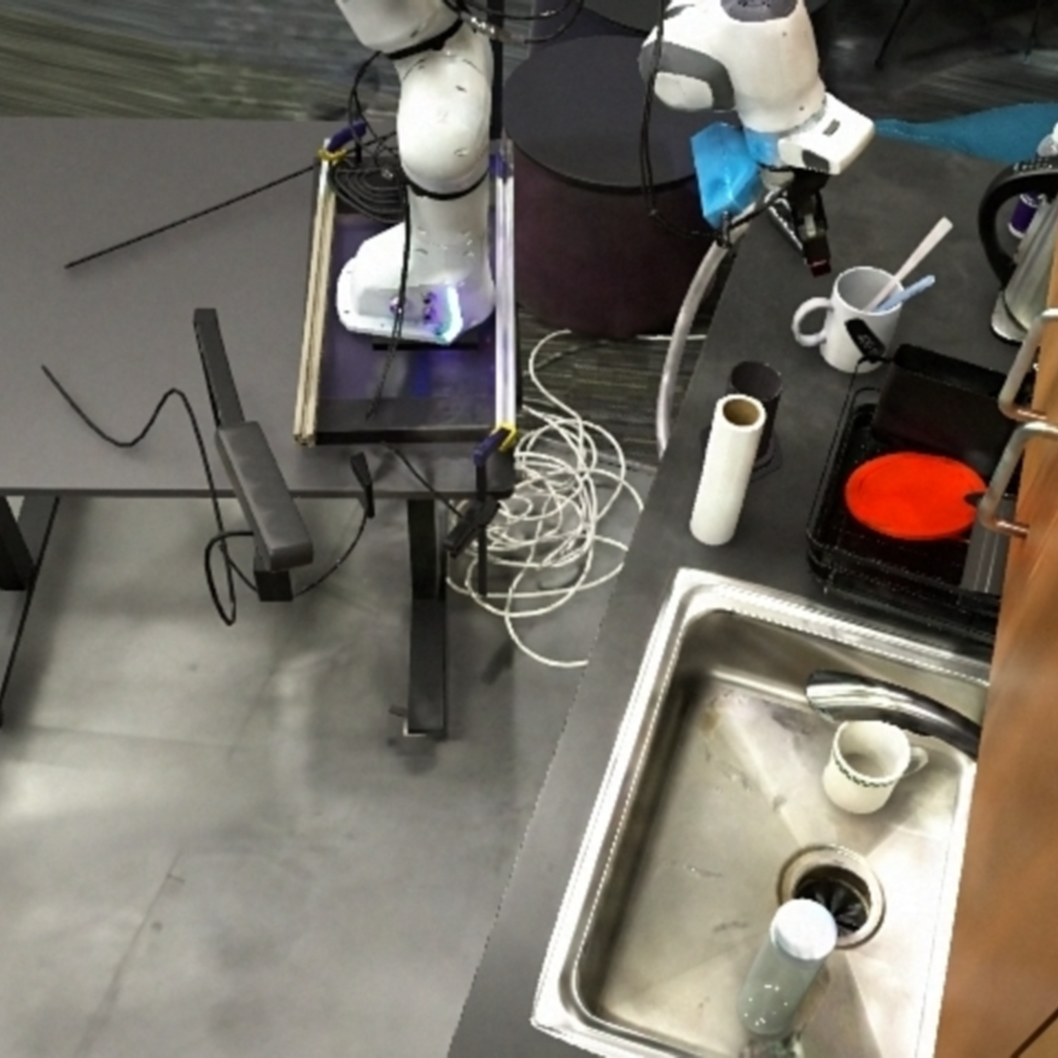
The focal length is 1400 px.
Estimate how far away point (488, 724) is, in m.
2.465
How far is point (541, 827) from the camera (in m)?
1.410
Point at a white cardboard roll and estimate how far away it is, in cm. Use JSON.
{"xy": [730, 463], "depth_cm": 151.2}
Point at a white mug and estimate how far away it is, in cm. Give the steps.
Pixel: (858, 768)
Opposite edges: (837, 734), (892, 789)
Apparent size = √((892 - 837)² + (789 - 734)²) = 78 px
Actual size ≈ 8.1 cm
Distance = focal length × actual size / apparent size = 1400 × 8.1 / 78 = 145.4 cm
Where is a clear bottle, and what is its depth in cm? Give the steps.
Pixel: (761, 995)
Opposite edges: (747, 974), (799, 1004)
Apparent size = √((799 - 747)² + (1004 - 974)²) = 60 px
Actual size ≈ 5.5 cm
Distance = focal length × actual size / apparent size = 1400 × 5.5 / 60 = 128.3 cm
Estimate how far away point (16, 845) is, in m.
2.307
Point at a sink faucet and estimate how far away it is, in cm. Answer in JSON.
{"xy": [829, 704], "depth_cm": 129.2}
